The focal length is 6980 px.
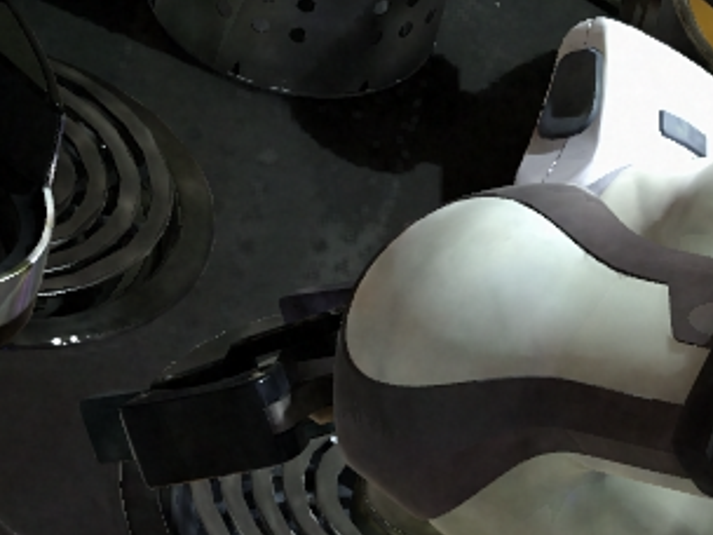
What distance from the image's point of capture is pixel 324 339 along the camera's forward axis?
213.8cm

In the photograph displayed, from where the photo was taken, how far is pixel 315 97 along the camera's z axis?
275.9 cm

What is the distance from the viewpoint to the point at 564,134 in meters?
2.075

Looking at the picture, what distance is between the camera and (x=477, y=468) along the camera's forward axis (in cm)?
189.5

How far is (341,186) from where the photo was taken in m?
2.720

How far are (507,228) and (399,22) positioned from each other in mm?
845

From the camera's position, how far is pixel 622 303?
1.871 m

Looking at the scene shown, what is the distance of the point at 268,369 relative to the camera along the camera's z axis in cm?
210.6

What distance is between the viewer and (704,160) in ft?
6.700

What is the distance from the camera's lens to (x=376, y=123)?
275.7 cm

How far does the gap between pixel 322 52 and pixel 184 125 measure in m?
0.063

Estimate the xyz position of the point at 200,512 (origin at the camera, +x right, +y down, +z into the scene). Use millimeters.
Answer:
(-57, 89, 2533)

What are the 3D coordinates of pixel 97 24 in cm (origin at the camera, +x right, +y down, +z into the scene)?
(-10.3, -9.6, 276.9)

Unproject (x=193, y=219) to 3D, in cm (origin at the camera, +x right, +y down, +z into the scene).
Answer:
(-6.2, -1.8, 267.8)
